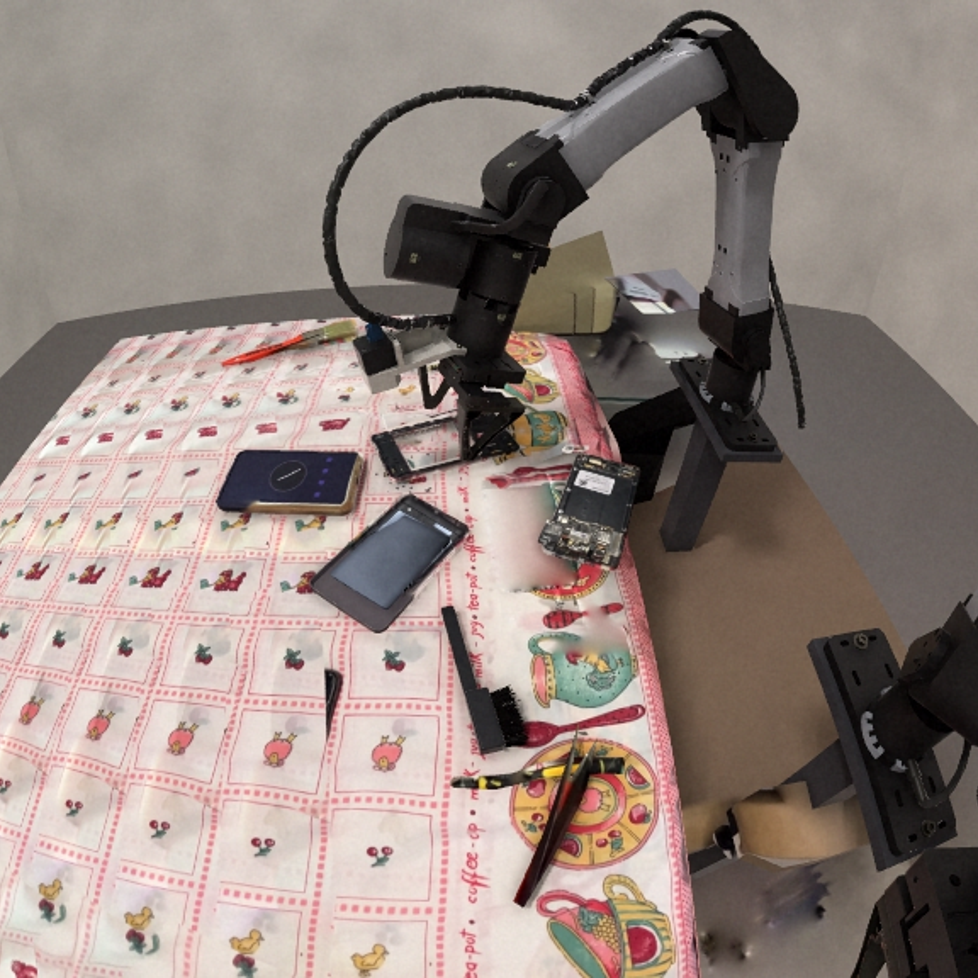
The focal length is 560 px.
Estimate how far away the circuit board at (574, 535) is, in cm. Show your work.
True span ≈ 6.4 cm
Endpoints: (543, 526), (609, 545)
Apparent span = √((609 − 543)² + (545 − 526)²) = 69 px
Depth = focal length × true span / apparent span = 560 × 6.4 / 69 = 51.9 cm
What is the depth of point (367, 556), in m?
0.498
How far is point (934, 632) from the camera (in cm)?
26.3
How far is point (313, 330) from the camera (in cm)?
82.9
